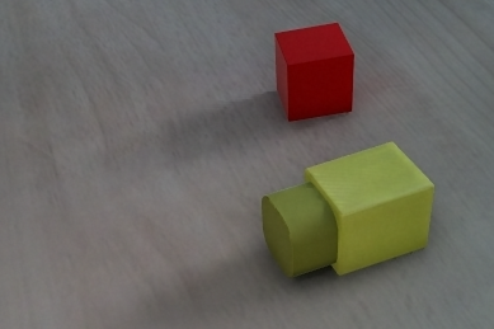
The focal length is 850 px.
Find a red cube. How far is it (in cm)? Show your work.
Pixel: (318, 56)
Edges: (308, 28), (322, 115)
Size in pixels = sqrt((322 - 308)^2 + (115 - 28)^2) = 88 px
Real size: about 4.1 cm
Distance from the camera = focal length * real size / size in pixels = 850 * 4.1 / 88 = 39.6 cm
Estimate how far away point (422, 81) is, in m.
0.40
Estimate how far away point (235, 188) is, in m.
0.37
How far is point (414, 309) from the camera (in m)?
0.30
